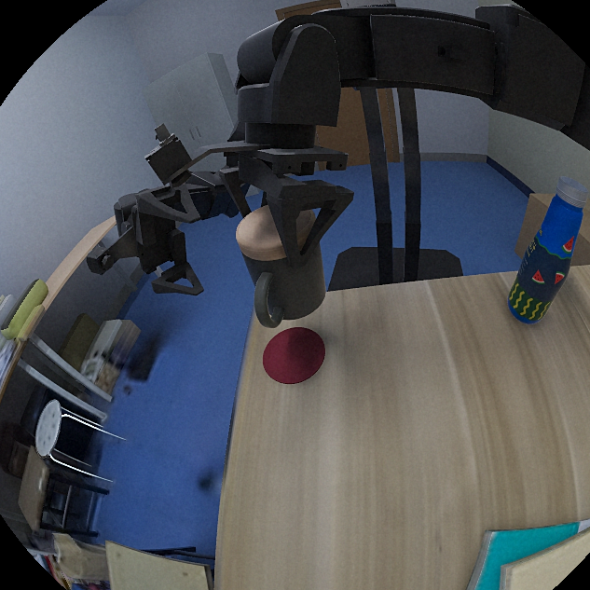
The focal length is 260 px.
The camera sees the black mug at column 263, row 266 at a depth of 22.5cm.
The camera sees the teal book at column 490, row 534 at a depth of 11.2cm.
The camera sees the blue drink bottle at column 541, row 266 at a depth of 20.6cm.
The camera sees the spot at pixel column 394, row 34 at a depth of 11.0cm.
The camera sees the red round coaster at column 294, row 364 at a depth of 34.1cm.
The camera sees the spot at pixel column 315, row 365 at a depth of 33.1cm.
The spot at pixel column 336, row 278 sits 114.1cm from the camera.
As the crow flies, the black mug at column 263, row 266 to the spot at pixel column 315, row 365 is 16.9cm.
